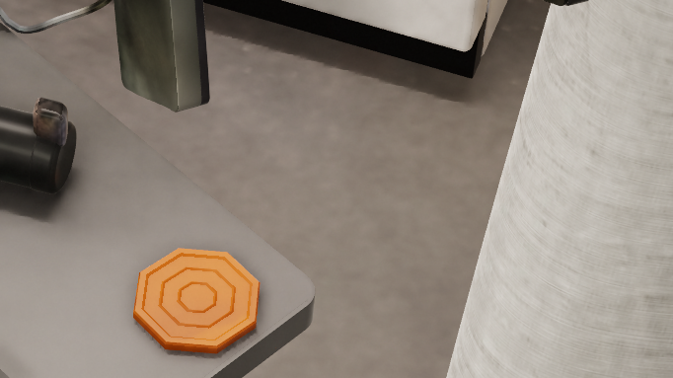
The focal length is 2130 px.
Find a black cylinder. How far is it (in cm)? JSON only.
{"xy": [37, 141], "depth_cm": 112.5}
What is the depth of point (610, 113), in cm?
57.3
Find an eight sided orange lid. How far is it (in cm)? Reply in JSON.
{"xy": [226, 304], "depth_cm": 110.4}
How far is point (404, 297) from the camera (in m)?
2.19
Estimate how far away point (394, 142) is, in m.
2.34
